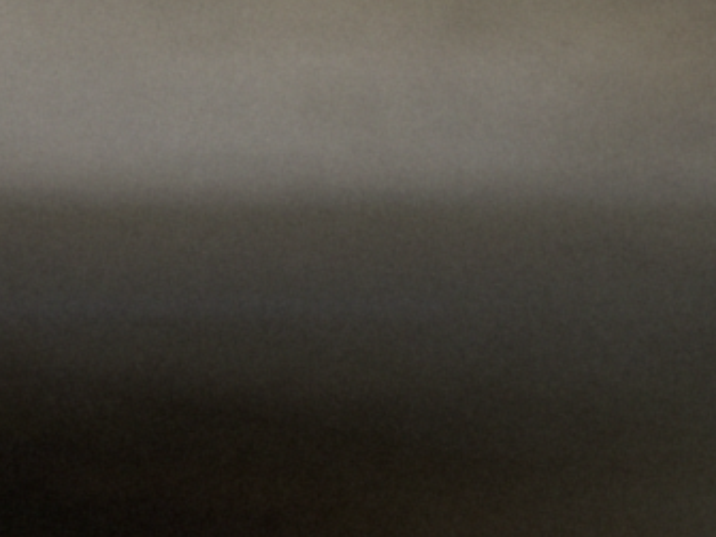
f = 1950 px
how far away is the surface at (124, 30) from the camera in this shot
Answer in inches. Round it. 7 in.
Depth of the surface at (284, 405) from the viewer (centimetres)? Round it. 27 cm.
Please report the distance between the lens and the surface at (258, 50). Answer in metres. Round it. 0.18 m.
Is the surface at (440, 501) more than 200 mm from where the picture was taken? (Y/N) Y.
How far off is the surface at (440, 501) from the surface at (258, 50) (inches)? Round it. 6 in.
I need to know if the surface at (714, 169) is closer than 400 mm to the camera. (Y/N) Y.
